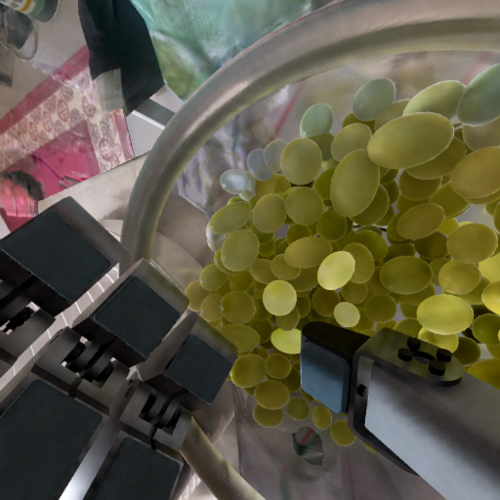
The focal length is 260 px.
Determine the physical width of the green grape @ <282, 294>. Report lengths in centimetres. 1.8
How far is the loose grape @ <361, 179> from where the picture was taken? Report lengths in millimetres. 100
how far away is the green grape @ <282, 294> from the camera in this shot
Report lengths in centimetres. 13.4
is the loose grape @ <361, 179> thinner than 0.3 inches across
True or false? false
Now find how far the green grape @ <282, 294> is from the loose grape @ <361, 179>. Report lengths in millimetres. 66
